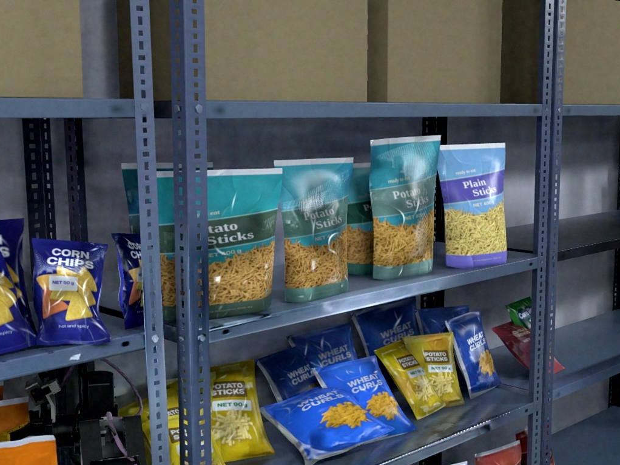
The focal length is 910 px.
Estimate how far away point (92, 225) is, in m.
1.898
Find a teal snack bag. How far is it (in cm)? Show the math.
Position in the image: (404, 224)
Edges: (400, 278), (405, 137)
Size in pixels = √((405 − 400)² + (278 − 137)²) = 141 px
True size ≈ 31.4 cm
Distance from the camera = focal length × true size ÷ size in pixels = 910 × 31.4 ÷ 141 = 202.7 cm
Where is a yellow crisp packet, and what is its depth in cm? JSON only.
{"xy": [429, 355], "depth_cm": 235.8}
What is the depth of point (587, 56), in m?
2.577
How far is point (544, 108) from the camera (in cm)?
227.5
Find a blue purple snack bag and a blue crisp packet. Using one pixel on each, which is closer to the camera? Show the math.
Blue purple snack bag: at (474, 208), depth ≈ 215.5 cm
Blue crisp packet: at (77, 302), depth ≈ 144.3 cm
Comparison: 144.3 < 215.5
Closer: blue crisp packet
